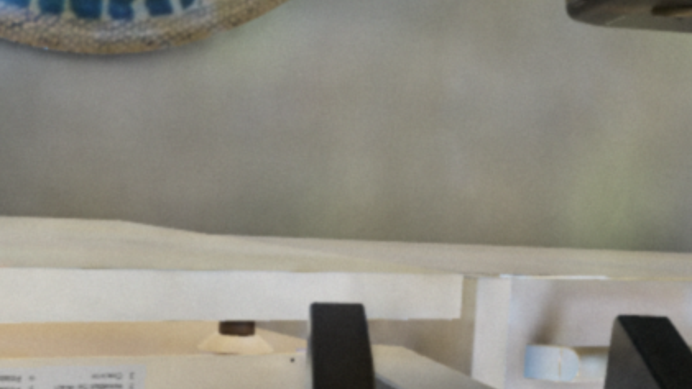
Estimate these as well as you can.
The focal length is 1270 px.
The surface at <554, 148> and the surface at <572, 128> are 26 mm apart.
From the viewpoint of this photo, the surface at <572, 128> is 1080 mm away.
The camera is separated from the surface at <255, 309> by 483 mm.
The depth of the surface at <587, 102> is 1088 mm.
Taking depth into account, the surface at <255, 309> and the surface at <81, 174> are 388 mm apart.
